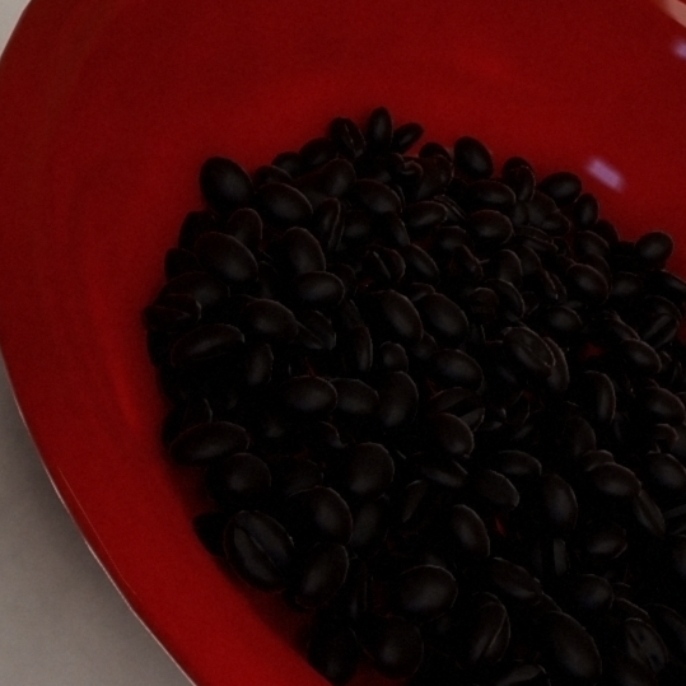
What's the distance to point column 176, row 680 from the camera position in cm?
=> The depth is 13.0 centimeters.
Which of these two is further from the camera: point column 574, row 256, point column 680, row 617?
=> point column 574, row 256
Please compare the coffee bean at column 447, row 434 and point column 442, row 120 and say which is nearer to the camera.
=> It looks like the coffee bean at column 447, row 434 is nearer.
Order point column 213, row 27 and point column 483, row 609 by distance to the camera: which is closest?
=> Point column 483, row 609 sits closer.
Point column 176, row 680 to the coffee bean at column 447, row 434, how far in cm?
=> About 4.8 centimeters apart.
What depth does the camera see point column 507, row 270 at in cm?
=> Roughly 16.8 centimeters from the viewpoint.
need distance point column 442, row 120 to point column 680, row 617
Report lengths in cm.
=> They're about 10.2 centimeters apart.
